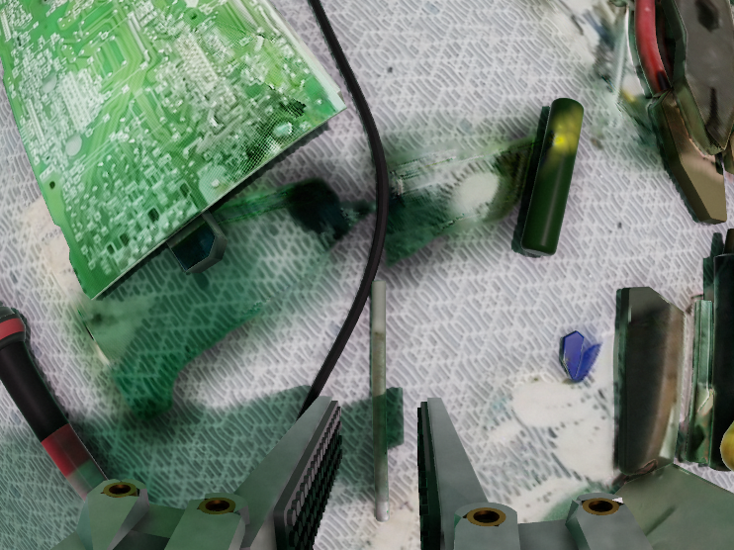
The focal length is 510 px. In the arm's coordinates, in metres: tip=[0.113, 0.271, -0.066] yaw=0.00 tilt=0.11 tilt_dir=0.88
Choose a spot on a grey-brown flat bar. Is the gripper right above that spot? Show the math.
Grey-brown flat bar: pixel (657, 419)
Spot straight below the gripper: (378, 412)
Error right in the picture ≈ 0.112 m
Error up in the picture ≈ -0.010 m
Picture right, in the arm's axes = (cos(yaw), sin(yaw)) = (cos(0.00), sin(0.00)) = (1.000, 0.000)
Picture up, in the arm's axes = (-sin(yaw), cos(yaw)) = (0.000, 1.000)
Move = error right · picture right + error up · picture up = 0.112 · (1.000, 0.000) + (-0.010) · (0.000, 1.000) = (0.112, -0.010) m
Target = tip + move = (0.113, 0.271) + (0.112, -0.010) = (0.225, 0.261) m
Length of the move = √(0.112² + (-0.010)²) = 0.112 m
Lined up (within 0.02 m)? 0.112 ≥ 0.02, so no
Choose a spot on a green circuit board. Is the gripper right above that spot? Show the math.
Green circuit board: pixel (108, 44)
Spot straight below the gripper: (378, 412)
Error right in the picture ≈ -0.114 m
Error up in the picture ≈ 0.142 m
Picture right, in the arm's axes = (cos(yaw), sin(yaw)) = (cos(0.00), sin(0.00)) = (1.000, 0.000)
Picture up, in the arm's axes = (-sin(yaw), cos(yaw)) = (0.000, 1.000)
Move = error right · picture right + error up · picture up = -0.114 · (1.000, 0.000) + 0.142 · (0.000, 1.000) = (-0.114, 0.142) m
Target = tip + move = (0.113, 0.271) + (-0.114, 0.142) = (-0.001, 0.413) m
Length of the move = √((-0.114)² + 0.142²) = 0.182 m
Lined up (within 0.02 m)? 0.182 ≥ 0.02, so no
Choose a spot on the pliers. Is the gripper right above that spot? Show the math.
Pliers: pixel (708, 104)
Spot straight below the gripper: (378, 412)
Error right in the picture ≈ 0.136 m
Error up in the picture ≈ 0.120 m
Picture right, in the arm's axes = (cos(yaw), sin(yaw)) = (cos(0.00), sin(0.00)) = (1.000, 0.000)
Picture up, in the arm's axes = (-sin(yaw), cos(yaw)) = (0.000, 1.000)
Move = error right · picture right + error up · picture up = 0.136 · (1.000, 0.000) + 0.120 · (0.000, 1.000) = (0.136, 0.120) m
Target = tip + move = (0.113, 0.271) + (0.136, 0.120) = (0.249, 0.391) m
Length of the move = √(0.136² + 0.120²) = 0.181 m
Lined up (within 0.02 m)? 0.181 ≥ 0.02, so no
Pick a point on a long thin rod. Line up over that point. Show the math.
Long thin rod: pixel (376, 286)
Spot straight below the gripper: (378, 412)
Error right in the picture ≈ -0.001 m
Error up in the picture ≈ 0.046 m
Picture right, in the arm's axes = (cos(yaw), sin(yaw)) = (cos(0.00), sin(0.00)) = (1.000, 0.000)
Picture up, in the arm's axes = (-sin(yaw), cos(yaw)) = (0.000, 1.000)
Move = error right · picture right + error up · picture up = -0.001 · (1.000, 0.000) + 0.046 · (0.000, 1.000) = (-0.001, 0.046) m
Target = tip + move = (0.113, 0.271) + (-0.001, 0.046) = (0.112, 0.317) m
Length of the move = √((-0.001)² + 0.046²) = 0.046 m
Lined up to begin with (within 0.02 m)? 0.046 ≥ 0.02, so no
